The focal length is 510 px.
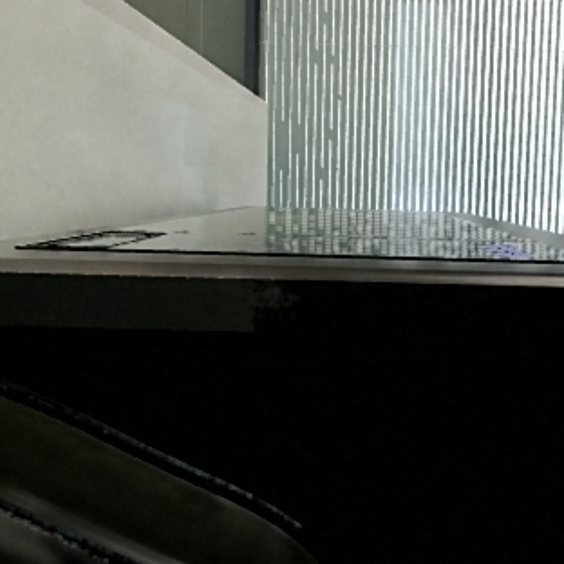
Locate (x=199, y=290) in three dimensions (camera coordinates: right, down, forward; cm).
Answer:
(-2.5, 0.1, 18.1)

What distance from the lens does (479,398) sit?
0.173 meters

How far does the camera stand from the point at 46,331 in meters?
0.194

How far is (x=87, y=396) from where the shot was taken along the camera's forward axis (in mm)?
196

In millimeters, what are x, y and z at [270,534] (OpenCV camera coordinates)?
(0, 39, 91)

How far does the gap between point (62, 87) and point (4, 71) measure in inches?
2.00

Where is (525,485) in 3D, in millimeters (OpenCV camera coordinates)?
(86, 69, 176)

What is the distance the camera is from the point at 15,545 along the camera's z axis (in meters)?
0.077

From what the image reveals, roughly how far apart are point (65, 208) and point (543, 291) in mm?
295

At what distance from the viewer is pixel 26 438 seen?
86mm

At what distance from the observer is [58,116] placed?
12.91 inches

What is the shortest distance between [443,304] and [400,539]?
8.3 cm

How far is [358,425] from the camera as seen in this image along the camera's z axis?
0.182m

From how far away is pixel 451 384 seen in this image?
174mm

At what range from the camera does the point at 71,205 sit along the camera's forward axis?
1.158 ft

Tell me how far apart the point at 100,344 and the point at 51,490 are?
0.376 ft
